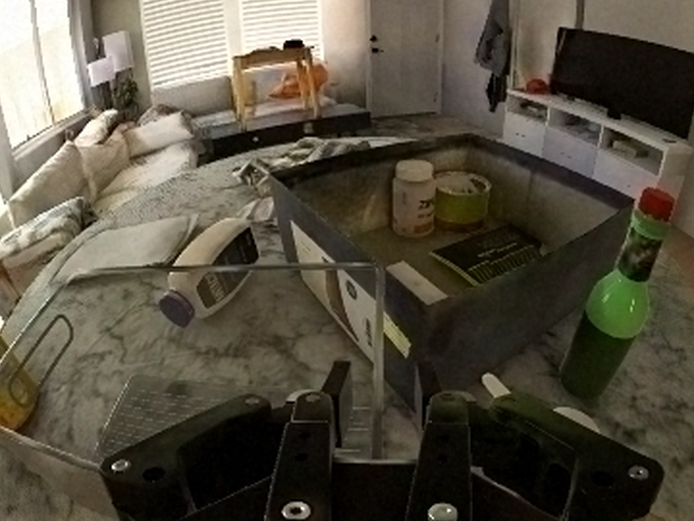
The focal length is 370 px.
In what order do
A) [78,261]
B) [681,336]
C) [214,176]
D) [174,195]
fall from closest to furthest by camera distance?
1. [681,336]
2. [78,261]
3. [174,195]
4. [214,176]

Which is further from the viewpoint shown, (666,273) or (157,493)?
(666,273)

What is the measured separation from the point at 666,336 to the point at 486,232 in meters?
0.27

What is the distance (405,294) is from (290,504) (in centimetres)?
17.0

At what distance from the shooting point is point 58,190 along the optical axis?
1.42 meters

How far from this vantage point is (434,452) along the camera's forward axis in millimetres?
72

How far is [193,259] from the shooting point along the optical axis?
36.0cm

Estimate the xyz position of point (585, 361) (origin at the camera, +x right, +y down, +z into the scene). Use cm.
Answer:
(18.1, 7.7, 23.8)

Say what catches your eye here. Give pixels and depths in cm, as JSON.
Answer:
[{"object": "green bottle", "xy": [587, 359], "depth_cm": 23.6}, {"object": "white pill bottle", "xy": [411, 199], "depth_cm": 45.5}, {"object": "round tub", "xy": [467, 197], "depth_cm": 45.6}]

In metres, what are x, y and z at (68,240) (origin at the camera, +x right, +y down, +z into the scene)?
(-0.946, -0.083, 1.029)

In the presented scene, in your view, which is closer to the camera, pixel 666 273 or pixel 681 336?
pixel 681 336

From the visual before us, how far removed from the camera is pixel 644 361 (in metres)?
0.27

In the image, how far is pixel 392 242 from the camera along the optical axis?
1.575 ft

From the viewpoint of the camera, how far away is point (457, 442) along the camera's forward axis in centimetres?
7.5

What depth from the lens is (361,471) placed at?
0.247ft

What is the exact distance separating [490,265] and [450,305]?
22.2 centimetres

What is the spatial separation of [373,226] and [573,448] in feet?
1.48

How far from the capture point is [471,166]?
536 mm
